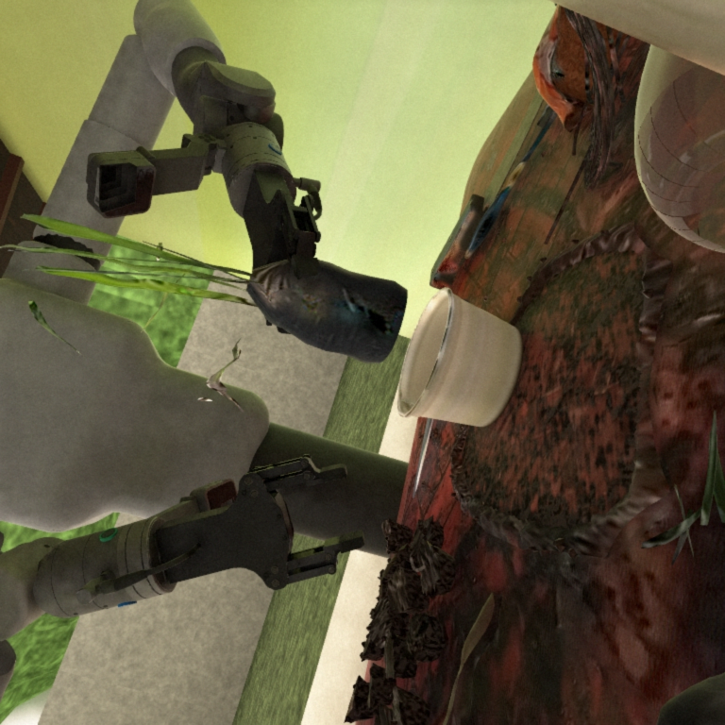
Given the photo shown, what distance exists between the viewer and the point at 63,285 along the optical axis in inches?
28.61

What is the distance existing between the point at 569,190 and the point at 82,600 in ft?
1.45

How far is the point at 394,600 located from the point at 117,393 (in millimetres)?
398

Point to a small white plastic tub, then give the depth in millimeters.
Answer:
[449,374], 411 millimeters

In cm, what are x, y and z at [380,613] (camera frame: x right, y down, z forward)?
(1.5, 20.9, 49.6)

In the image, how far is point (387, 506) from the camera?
2.443 ft

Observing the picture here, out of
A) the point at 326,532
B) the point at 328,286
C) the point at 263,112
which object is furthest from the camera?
the point at 326,532

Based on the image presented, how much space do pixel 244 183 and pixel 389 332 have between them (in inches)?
7.70

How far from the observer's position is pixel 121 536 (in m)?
0.44

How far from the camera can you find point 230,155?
507mm

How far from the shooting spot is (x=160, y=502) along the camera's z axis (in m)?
0.68

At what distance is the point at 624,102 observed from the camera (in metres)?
0.39

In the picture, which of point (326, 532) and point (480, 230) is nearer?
point (480, 230)

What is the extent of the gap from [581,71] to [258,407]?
1.615 feet

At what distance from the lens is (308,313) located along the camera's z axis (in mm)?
389

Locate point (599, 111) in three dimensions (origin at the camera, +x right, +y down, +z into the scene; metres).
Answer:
(0.145, -0.153, 0.363)

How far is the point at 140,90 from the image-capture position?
75.1 cm

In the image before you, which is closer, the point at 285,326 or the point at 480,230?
the point at 285,326
